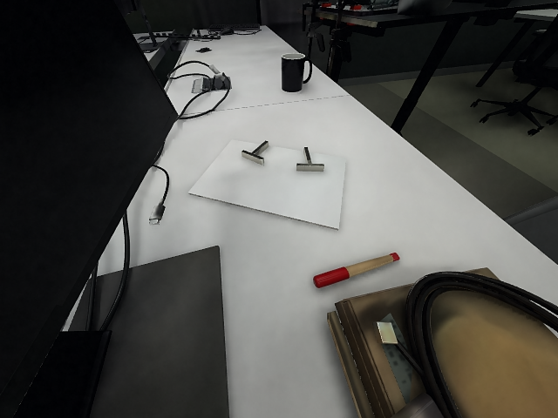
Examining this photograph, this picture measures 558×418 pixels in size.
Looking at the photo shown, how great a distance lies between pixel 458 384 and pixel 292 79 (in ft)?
2.541

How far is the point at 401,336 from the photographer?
0.161m

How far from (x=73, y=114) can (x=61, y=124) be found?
13 mm

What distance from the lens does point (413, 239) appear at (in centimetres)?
26.9

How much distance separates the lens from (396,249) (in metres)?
0.259

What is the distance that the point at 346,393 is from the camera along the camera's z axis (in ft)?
0.557

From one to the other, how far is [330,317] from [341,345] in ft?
0.085

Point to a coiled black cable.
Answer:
(420, 304)

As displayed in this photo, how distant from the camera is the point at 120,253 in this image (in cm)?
26.3

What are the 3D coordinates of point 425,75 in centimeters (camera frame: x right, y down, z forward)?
(102.2, -93.1, 115.2)

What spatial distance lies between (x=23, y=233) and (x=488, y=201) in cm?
203.2

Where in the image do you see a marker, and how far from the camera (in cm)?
(391, 257), 23.9 cm

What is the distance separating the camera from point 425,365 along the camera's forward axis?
0.448 feet

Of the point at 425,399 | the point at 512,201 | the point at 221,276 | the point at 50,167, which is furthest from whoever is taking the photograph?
the point at 512,201

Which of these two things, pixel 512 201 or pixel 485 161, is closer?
pixel 512 201

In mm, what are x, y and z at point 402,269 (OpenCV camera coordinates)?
(179, 88, 241)

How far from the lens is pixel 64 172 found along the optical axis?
0.107 meters

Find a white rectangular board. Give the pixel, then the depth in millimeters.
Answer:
[317,186], 332 millimeters

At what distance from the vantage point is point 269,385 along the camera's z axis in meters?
0.174

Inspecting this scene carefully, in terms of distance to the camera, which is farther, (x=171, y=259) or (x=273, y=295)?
(x=171, y=259)

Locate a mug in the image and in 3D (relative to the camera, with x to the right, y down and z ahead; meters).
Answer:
(294, 73), at (0.054, -0.478, 0.583)
